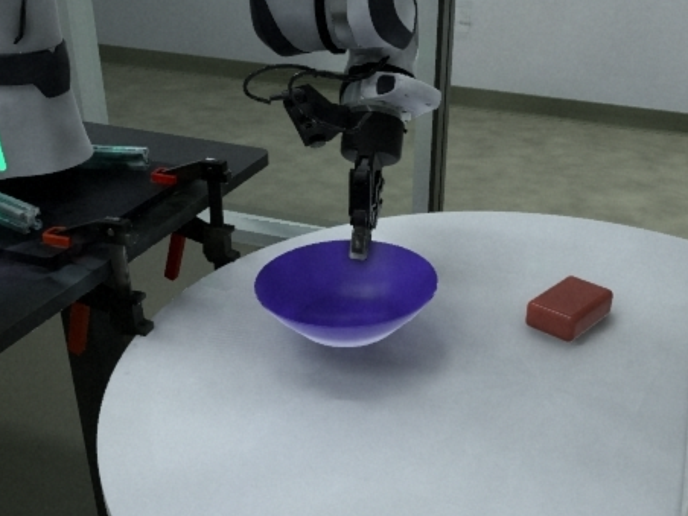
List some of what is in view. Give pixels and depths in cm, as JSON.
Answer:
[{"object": "red rounded rectangular block", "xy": [560, 312], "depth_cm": 99.5}, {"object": "purple dish", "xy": [361, 302], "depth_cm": 102.1}]

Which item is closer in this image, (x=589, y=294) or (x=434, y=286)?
(x=434, y=286)

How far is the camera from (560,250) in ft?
4.011

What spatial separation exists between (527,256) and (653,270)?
0.169 metres

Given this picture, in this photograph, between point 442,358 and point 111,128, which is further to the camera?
point 111,128

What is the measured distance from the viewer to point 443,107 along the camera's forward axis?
2.538 m

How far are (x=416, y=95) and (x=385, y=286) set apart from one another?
0.222 meters

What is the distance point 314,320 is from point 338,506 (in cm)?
27.2

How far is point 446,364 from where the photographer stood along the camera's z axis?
0.963m

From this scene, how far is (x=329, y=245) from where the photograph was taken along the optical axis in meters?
1.053

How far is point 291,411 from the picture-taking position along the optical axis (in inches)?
34.90

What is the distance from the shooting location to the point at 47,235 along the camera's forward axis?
100.0 cm

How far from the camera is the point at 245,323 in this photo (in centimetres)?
104.4

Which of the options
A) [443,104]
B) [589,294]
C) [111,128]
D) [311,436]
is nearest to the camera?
[311,436]

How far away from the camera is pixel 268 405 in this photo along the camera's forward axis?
896 mm

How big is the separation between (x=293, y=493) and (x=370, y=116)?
1.538 feet

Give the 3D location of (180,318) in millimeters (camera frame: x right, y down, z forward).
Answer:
(-194, 73, 1054)

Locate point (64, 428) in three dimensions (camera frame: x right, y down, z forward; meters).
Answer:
(-0.648, 0.397, 2.062)
